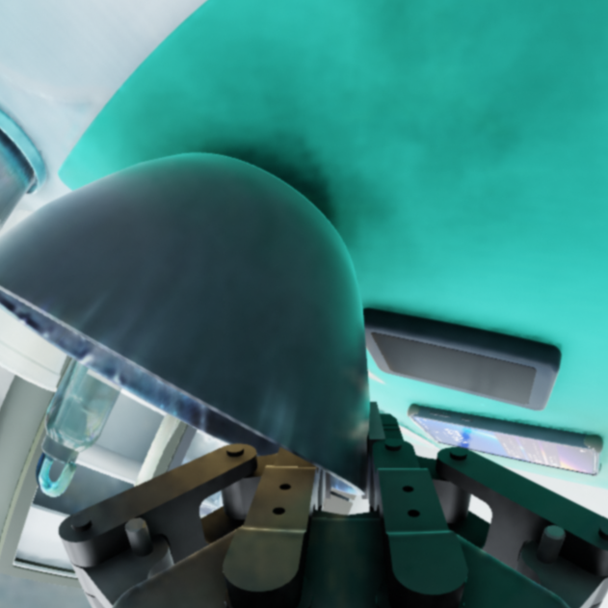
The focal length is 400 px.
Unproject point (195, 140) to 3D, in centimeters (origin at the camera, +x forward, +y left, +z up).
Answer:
(15.3, 4.5, 6.9)

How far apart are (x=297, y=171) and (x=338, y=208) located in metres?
0.02

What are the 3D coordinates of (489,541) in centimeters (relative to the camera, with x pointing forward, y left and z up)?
(7.9, -4.6, -5.8)

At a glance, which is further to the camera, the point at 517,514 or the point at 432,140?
the point at 432,140

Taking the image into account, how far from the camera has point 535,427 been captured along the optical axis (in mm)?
244

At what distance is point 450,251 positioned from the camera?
5.80 inches

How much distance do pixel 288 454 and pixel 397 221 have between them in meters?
0.09

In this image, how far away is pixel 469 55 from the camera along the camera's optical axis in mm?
80

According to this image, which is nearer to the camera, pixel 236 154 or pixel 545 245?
pixel 545 245

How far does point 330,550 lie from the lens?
6.4cm

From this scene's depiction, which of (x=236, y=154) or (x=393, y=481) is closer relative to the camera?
(x=393, y=481)

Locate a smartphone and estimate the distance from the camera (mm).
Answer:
[458,427], 294 mm

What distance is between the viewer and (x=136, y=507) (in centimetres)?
7.7

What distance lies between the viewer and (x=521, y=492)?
0.251 ft

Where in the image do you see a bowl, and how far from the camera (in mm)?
(205, 252), 86 mm

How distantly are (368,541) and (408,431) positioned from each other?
1.194 ft

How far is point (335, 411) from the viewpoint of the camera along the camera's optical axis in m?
0.09

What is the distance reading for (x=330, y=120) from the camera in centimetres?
12.0

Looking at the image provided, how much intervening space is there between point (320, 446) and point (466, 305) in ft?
0.39
